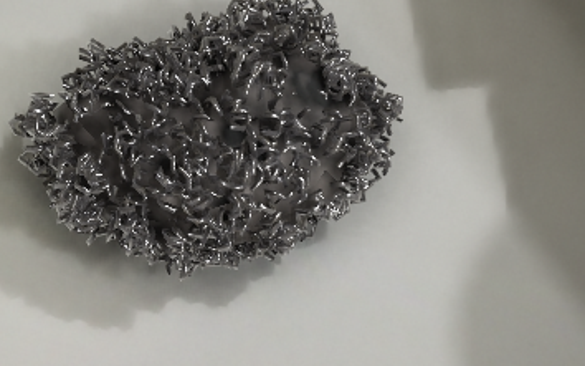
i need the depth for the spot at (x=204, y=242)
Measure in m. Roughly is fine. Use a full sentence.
The z-distance from the camera to the spot at (x=204, y=242) is 0.48 m.
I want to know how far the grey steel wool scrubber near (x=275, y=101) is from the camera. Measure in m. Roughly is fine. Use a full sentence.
Relative to the camera, the grey steel wool scrubber near (x=275, y=101) sits at a depth of 0.49 m.
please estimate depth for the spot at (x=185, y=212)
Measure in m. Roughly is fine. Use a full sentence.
The camera's distance to the spot at (x=185, y=212) comes out to 0.48 m.
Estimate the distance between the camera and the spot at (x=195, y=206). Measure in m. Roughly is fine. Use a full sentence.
The distance between the lens and the spot at (x=195, y=206) is 0.48 m.
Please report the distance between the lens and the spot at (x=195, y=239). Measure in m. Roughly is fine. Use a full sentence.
The spot at (x=195, y=239) has a depth from the camera of 0.49 m.
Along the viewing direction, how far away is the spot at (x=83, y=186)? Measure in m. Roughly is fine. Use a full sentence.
The estimated depth of the spot at (x=83, y=186) from the camera is 0.49 m.
